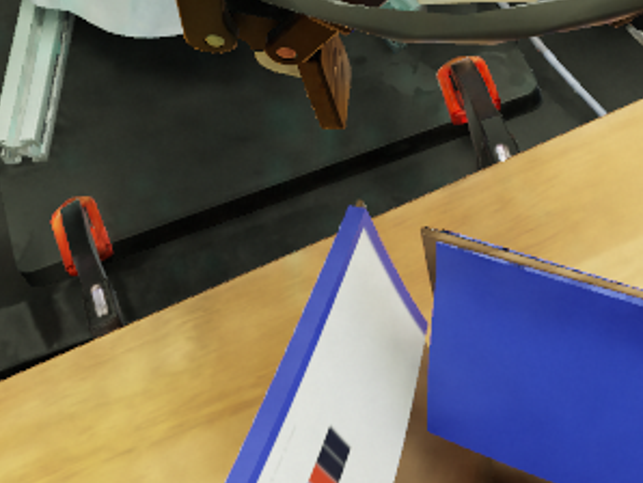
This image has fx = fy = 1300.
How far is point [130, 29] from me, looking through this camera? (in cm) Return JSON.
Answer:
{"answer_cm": 73.6}
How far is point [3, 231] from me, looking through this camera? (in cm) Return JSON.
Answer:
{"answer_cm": 75.8}
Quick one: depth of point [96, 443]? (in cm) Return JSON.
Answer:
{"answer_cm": 58.3}
